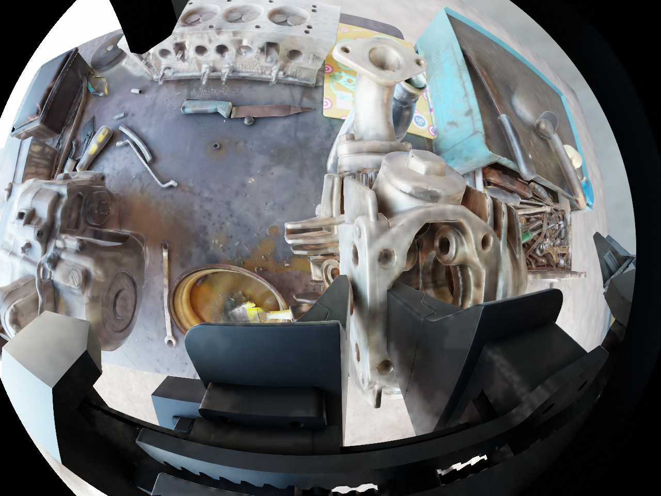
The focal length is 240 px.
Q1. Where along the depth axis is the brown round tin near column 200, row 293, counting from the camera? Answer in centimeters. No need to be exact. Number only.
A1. 33

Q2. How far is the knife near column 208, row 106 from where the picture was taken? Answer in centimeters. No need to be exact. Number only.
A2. 33

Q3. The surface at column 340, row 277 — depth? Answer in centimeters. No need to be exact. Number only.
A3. 10

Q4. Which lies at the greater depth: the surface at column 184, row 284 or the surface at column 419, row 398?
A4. surface at column 184, row 284

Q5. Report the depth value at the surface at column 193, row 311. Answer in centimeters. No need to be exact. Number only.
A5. 32

